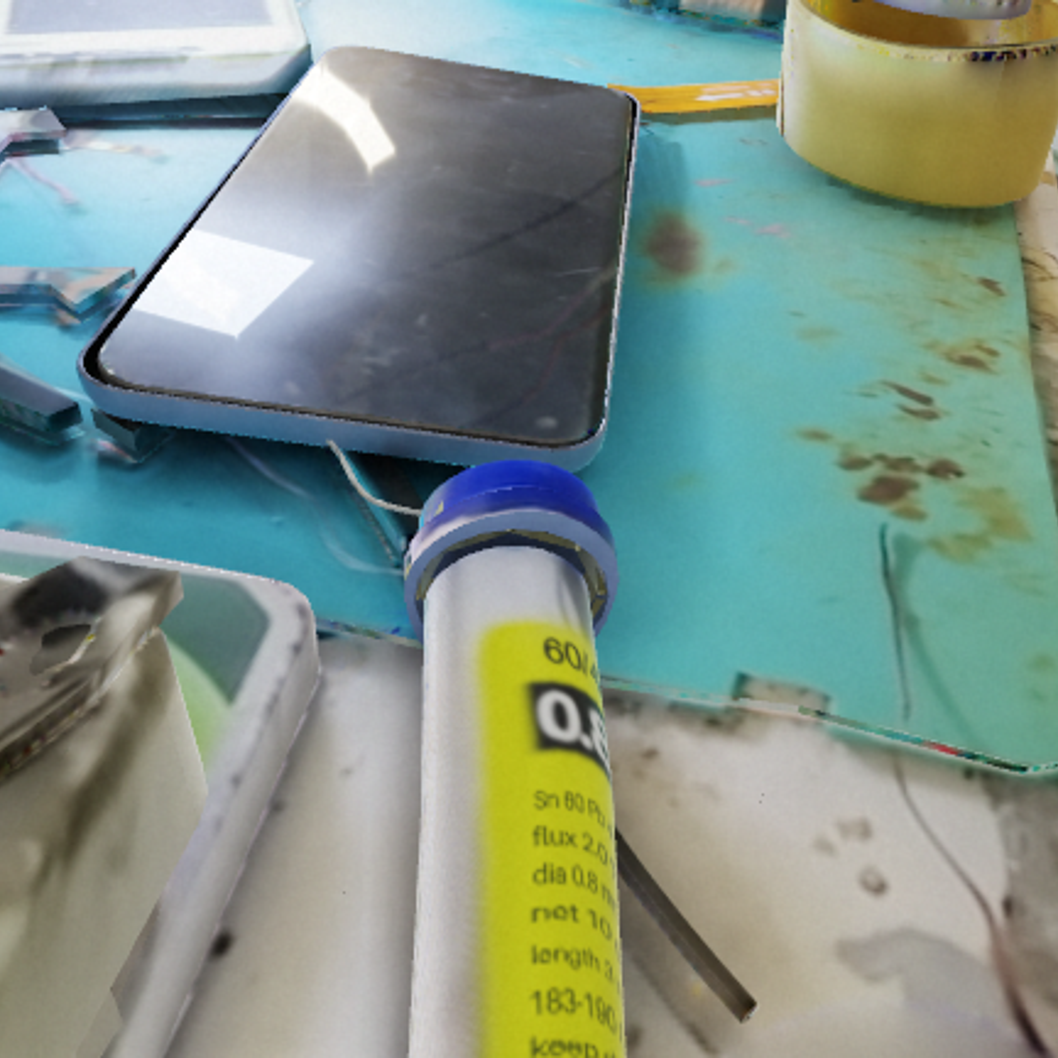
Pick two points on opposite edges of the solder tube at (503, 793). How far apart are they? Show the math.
Physical span ≈ 1.9 cm
Endpoints: (421, 793), (612, 793)
Span in pixels = 612 - 421 = 191 px
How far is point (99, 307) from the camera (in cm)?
20.7
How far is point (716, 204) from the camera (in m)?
0.27
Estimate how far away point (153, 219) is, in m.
0.23
